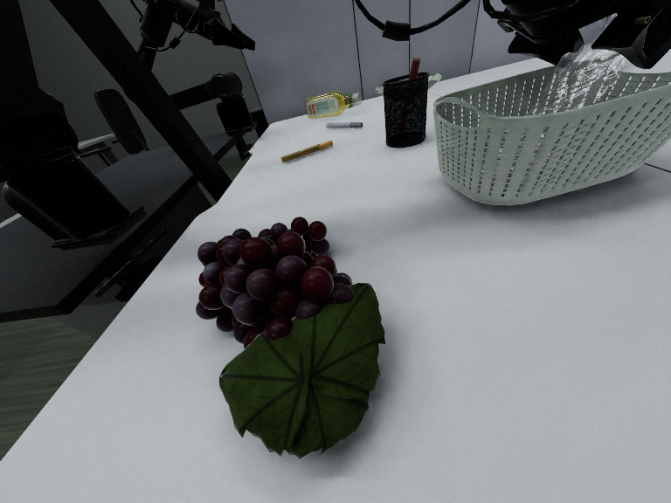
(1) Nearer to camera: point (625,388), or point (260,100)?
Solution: Point (625,388).
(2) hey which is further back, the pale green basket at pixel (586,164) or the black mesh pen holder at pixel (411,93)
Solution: The black mesh pen holder.
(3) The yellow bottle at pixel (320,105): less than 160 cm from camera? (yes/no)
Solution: Yes.
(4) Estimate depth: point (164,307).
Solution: 24.6 cm.
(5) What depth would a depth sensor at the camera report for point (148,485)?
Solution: 13.4 cm.
